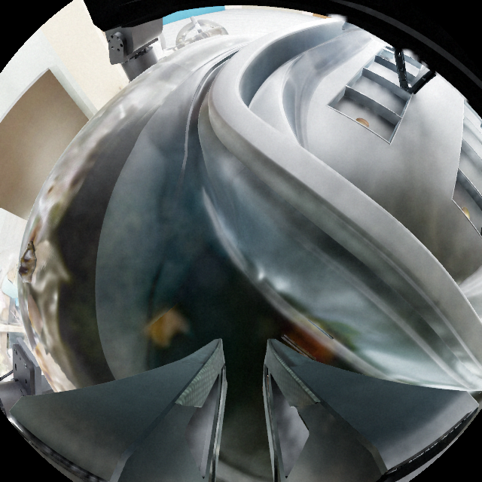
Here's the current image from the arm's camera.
**How far off is point (416, 155) from the fingertips in each gripper direction in cm? Round it. Answer in JSON. Positive means right and up and forward.**
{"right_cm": 14, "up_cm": 12, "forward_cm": 4}

**In which direction and by how much should the end effector translate sideways to align with point (436, 176) in cm? Round it. Answer in JSON. Positive means right.**
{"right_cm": 16}

**Does point (425, 196) lie left or right of the jaws? Answer in JSON.**
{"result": "right"}

**How much farther forward along the gripper's pointing direction is point (436, 176) than the fingertips in cm? Round it. Answer in JSON.**
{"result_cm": 3}

